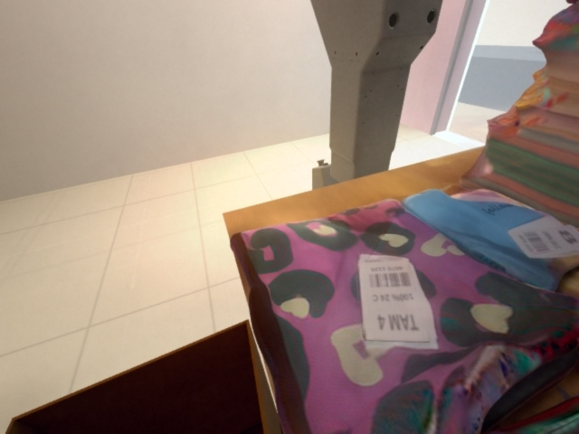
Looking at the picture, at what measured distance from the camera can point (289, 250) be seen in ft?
0.76

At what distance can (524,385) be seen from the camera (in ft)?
0.48

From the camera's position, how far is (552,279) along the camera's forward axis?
187 mm

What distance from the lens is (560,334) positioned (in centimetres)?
14.0

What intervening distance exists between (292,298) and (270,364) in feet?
0.17

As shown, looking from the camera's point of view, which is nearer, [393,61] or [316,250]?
[316,250]

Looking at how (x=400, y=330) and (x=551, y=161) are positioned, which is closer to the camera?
(x=400, y=330)

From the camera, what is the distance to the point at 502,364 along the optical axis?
0.421 feet

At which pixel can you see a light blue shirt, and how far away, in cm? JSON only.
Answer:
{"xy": [508, 243], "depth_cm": 22.2}

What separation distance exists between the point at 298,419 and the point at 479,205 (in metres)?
0.28

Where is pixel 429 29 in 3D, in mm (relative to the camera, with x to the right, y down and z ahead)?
(355, -476, 633)

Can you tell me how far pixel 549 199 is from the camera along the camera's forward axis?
0.27 m

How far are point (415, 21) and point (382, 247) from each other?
661mm

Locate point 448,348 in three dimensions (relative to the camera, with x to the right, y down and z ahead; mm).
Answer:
(99, 82, 155)

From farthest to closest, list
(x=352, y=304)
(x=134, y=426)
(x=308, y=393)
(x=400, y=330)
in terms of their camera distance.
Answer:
(x=134, y=426) > (x=352, y=304) > (x=400, y=330) > (x=308, y=393)

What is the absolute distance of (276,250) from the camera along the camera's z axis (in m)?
0.23

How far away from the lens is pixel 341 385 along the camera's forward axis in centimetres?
14.2

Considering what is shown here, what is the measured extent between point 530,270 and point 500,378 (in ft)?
0.37
